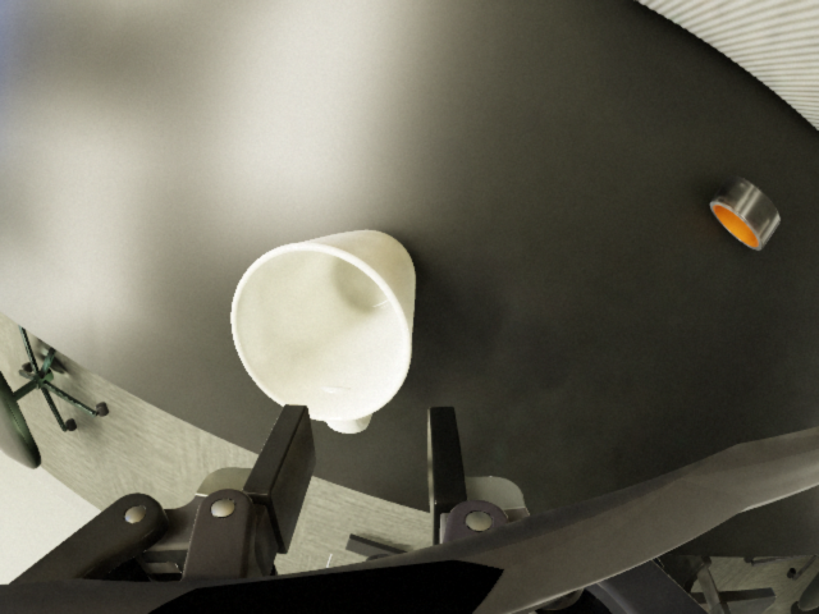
**Question:** Report fingertip-to-tape roll located at (760, 221) range. (Unit: mm)
**Answer:** 243

**Question:** For the TCP to reach the point at (39, 257), what translation is needed in the TCP frame? (Unit: mm) Use signs: + is right and down and forward.
**Answer:** [-384, -16, +217]

**Question:** Horizontal alignment with the white mug requires moving which way, left or right?
**Answer:** left

